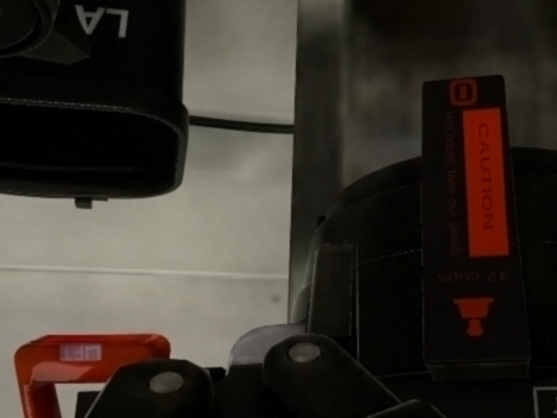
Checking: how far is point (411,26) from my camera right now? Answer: 48.6 cm
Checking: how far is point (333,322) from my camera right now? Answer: 13.2 cm
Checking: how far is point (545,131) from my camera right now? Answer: 44.5 cm
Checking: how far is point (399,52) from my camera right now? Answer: 48.2 cm
